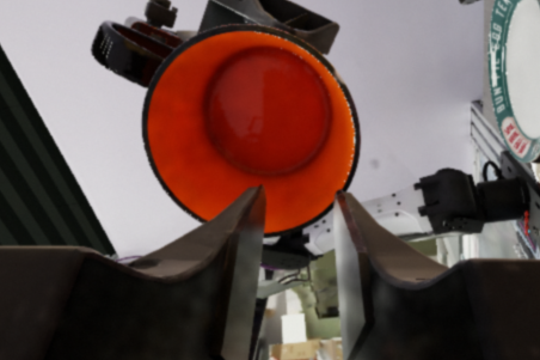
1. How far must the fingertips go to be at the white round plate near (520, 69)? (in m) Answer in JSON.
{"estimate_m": 0.446}
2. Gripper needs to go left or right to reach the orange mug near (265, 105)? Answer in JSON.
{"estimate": "left"}
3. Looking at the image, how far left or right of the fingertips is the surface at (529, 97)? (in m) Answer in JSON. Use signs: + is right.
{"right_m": 0.252}
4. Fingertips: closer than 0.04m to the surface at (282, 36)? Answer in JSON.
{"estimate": false}
